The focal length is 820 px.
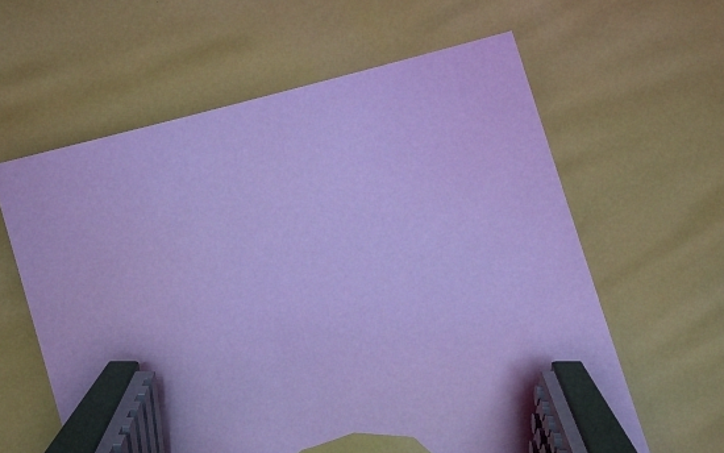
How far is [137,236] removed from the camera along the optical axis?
14.2cm

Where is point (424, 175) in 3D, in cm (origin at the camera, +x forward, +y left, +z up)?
(14.6, -1.1, 0.9)

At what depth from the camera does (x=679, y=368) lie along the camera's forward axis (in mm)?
142

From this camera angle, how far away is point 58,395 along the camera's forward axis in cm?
13.9

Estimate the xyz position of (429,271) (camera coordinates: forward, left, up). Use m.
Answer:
(0.144, -0.012, -0.008)

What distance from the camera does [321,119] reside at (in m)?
0.15

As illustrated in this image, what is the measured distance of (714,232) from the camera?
0.14 metres

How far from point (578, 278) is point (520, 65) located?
4.0 centimetres

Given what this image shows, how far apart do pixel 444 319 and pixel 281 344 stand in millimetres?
29

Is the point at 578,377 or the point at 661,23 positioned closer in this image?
the point at 578,377

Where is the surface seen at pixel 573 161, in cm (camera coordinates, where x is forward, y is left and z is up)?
(14.7, -3.8, 1.2)

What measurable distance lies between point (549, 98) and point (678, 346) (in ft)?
0.16

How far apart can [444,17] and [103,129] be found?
65 mm

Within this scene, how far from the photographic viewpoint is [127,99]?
0.492 feet

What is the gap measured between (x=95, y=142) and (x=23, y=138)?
0.02m

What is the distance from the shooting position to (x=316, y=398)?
141 mm

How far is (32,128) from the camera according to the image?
14.9 cm

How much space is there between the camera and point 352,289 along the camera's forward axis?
14.3 cm

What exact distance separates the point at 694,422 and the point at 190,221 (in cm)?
9.4

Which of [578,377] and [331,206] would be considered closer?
[578,377]
